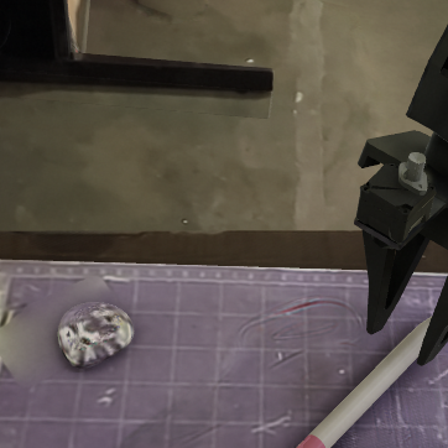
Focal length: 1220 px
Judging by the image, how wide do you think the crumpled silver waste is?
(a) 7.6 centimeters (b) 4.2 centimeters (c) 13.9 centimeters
b

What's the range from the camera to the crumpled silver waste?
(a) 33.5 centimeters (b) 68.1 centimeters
b

